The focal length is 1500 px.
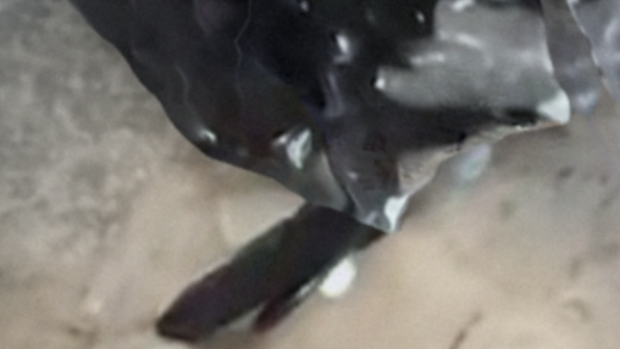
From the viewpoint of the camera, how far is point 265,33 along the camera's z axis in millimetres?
398

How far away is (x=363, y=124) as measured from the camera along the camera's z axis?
16.06 inches

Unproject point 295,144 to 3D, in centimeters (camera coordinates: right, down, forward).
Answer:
(-0.4, -0.8, 40.9)

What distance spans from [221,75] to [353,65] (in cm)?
3.8

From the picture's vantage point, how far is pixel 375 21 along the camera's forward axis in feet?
1.337

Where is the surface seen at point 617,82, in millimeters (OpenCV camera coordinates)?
(87, -26, 423)

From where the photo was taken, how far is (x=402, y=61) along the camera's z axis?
1.374ft

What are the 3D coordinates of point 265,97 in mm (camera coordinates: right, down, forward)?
(-12, -21, 405)

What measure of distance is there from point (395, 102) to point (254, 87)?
4.0 cm

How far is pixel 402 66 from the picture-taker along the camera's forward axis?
1.371ft

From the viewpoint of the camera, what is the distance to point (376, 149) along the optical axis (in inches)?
15.84

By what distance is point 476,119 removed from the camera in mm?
420

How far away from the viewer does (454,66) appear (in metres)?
0.423

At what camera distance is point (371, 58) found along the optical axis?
41.7 centimetres

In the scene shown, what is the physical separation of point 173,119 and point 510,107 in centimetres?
9.5
